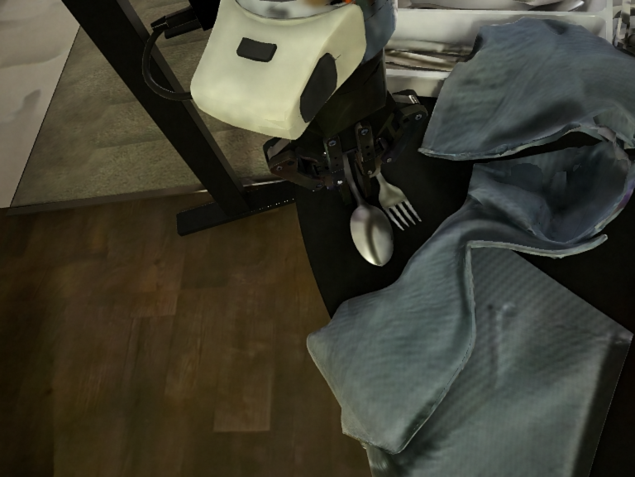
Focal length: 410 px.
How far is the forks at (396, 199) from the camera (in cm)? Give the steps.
True size ≈ 2.5 cm
Opposite edges: (383, 208), (404, 194)
Apparent size = sqrt((404 - 383)^2 + (208 - 194)^2) = 25 px
Depth = focal length * true size / apparent size = 410 * 2.5 / 25 = 41.0 cm
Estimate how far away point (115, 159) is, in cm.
154.0
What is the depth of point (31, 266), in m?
1.395
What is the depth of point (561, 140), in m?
0.397
